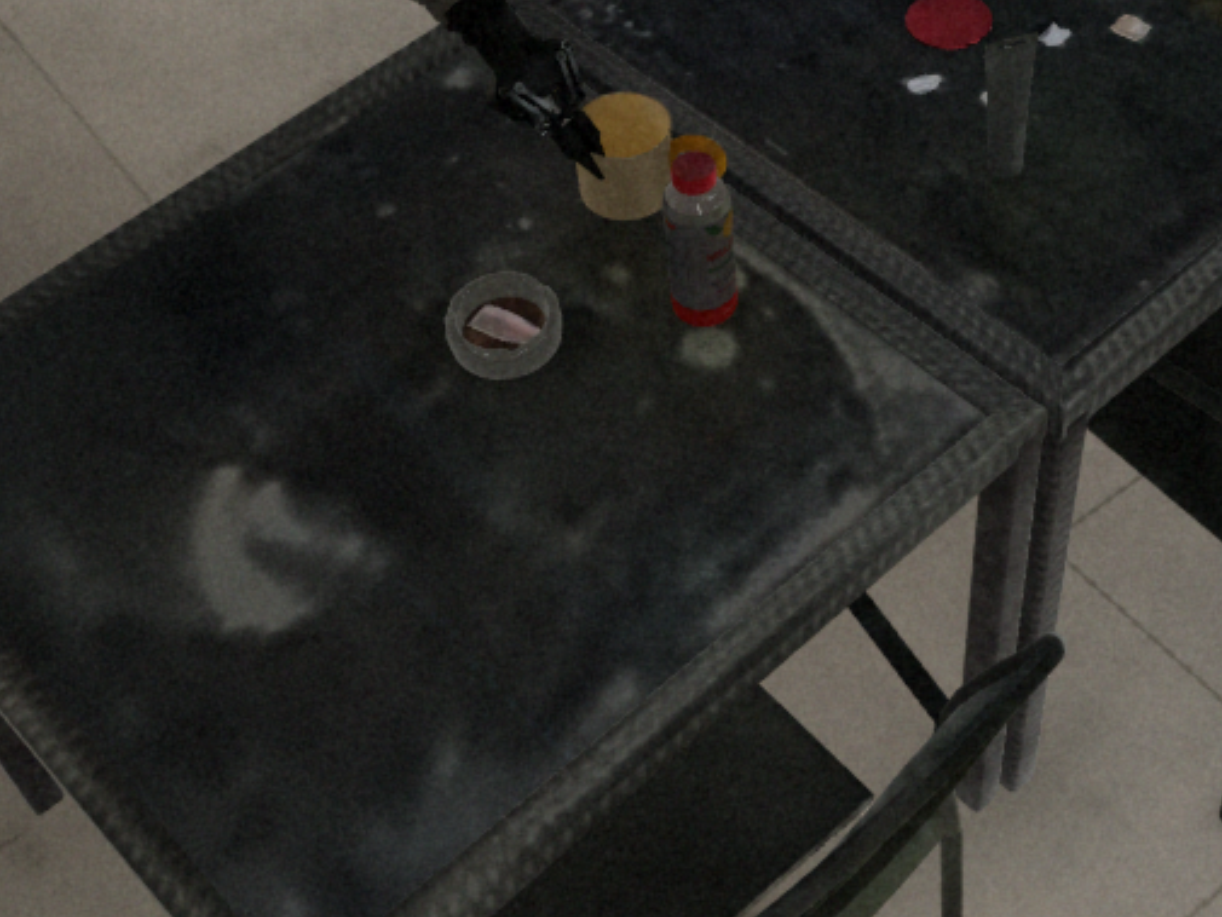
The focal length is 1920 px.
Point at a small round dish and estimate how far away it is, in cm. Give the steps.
Pixel: (490, 349)
Opposite edges: (445, 325), (560, 325)
Size in the image = 560 - 445 = 115 px
True size ~ 10.5 cm
Depth = focal length * true size / size in the image = 1920 * 10.5 / 115 = 175.3 cm
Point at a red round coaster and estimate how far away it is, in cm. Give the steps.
Pixel: (966, 27)
Opposite edges: (905, 19), (991, 19)
Size in the image = 991 - 905 = 86 px
True size ~ 9.0 cm
Depth = focal length * true size / size in the image = 1920 * 9.0 / 86 = 200.9 cm
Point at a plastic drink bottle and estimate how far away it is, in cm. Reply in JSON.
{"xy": [717, 301], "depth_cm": 172.3}
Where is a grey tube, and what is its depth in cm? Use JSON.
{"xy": [1007, 136], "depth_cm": 181.4}
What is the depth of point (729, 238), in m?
1.684
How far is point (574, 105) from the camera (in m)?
1.714
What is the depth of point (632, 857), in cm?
172.2
